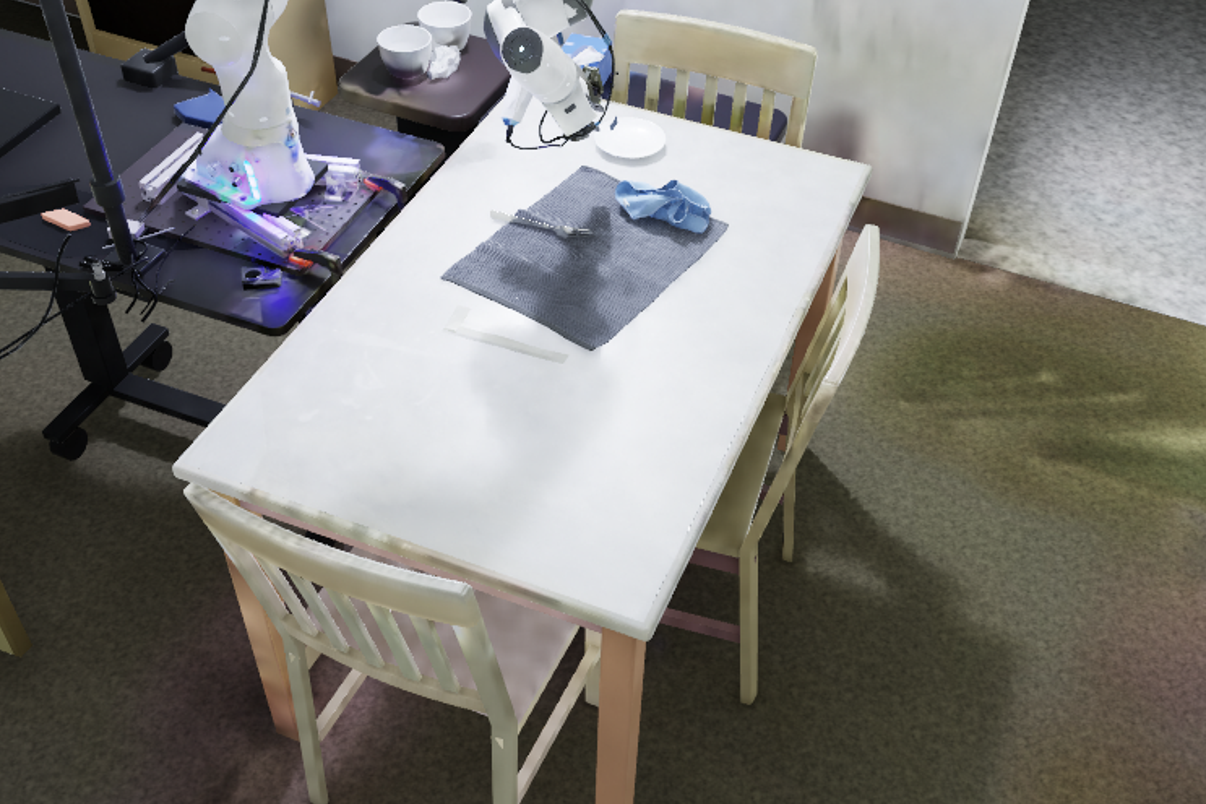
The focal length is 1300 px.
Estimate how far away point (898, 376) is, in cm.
322.4
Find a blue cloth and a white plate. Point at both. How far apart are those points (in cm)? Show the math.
Blue cloth: at (669, 205), depth ≈ 234.4 cm
White plate: at (622, 145), depth ≈ 253.3 cm
Offset in the image plane ≈ 17.4 cm
Depth offset = 253.3 - 234.4 = 18.9 cm
Total distance = √(offset in the image plane² + depth offset²) = √(17.4² + 18.9²) = 25.7 cm
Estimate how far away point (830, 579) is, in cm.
277.1
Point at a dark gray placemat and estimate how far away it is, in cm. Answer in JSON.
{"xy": [581, 275], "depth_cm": 225.0}
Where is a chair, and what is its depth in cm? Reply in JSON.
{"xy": [500, 684], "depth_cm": 184.3}
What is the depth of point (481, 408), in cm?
201.9
